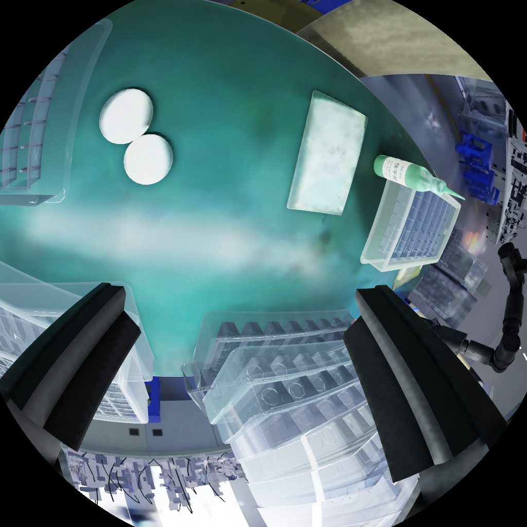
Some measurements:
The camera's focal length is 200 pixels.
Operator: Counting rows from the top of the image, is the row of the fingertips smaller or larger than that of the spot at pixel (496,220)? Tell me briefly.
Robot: The row number is larger for the fingertips.
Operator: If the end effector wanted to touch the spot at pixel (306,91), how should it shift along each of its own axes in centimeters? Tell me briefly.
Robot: 5.9 cm right, 15.1 cm up and 16.6 cm forward, gripper frame.
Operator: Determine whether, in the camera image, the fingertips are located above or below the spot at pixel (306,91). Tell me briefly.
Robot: In the camera image, the fingertips are below the spot at pixel (306,91).
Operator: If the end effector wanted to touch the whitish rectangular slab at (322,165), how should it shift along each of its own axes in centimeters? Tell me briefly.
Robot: 8.3 cm right, 6.1 cm up and 18.9 cm forward, gripper frame.
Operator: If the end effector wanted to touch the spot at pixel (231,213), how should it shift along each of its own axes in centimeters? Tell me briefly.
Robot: 2.6 cm left, 0.2 cm up and 16.4 cm forward, gripper frame.
